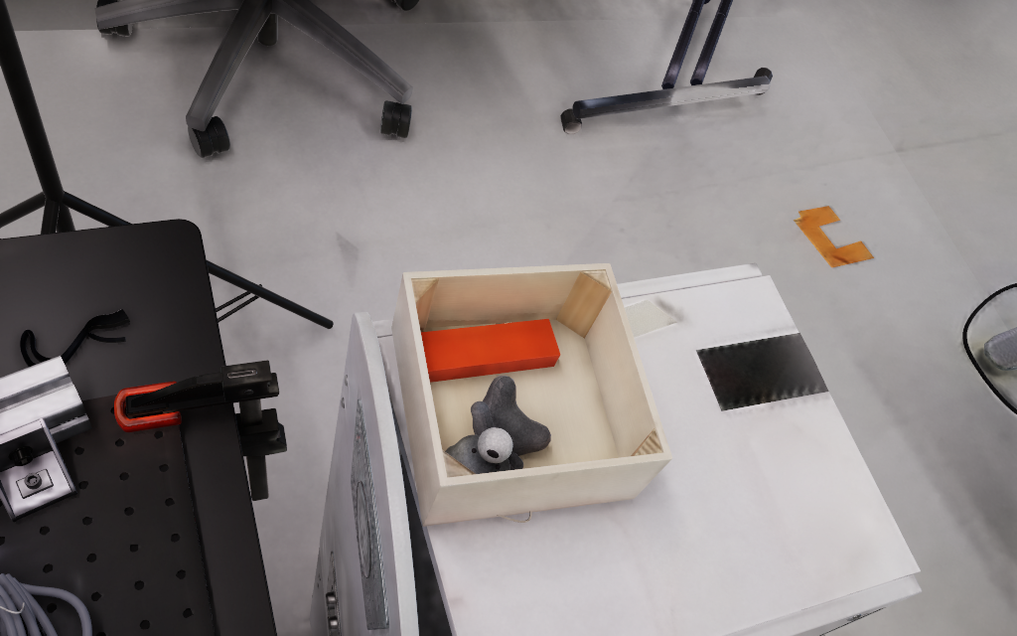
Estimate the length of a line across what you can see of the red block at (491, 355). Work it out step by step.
True size ≈ 3.1 cm
Opposite edges: (488, 325), (494, 374)
Size in the image = sqrt((494 - 488)^2 + (374 - 325)^2) = 49 px
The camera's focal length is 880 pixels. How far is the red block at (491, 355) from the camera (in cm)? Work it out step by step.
Depth = focal length * true size / size in the image = 880 * 3.1 / 49 = 55.7 cm
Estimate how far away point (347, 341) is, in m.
1.49
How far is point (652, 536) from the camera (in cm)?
52.4
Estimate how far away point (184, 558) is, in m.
0.57
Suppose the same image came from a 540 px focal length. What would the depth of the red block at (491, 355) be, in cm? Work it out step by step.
Depth = focal length * true size / size in the image = 540 * 3.1 / 49 = 34.2 cm
